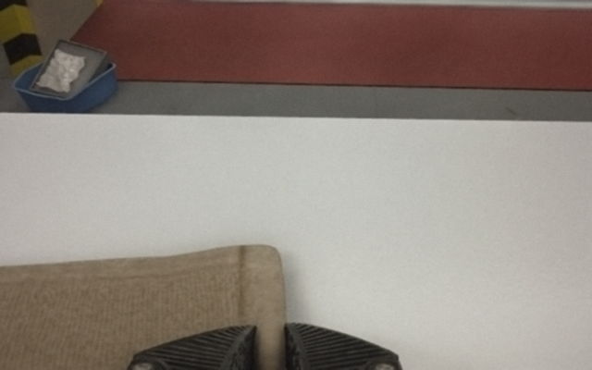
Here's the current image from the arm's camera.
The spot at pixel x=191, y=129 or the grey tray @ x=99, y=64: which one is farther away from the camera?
grey tray @ x=99, y=64
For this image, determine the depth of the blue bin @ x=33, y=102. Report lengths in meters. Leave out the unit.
1.814
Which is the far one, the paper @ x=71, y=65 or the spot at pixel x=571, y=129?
paper @ x=71, y=65
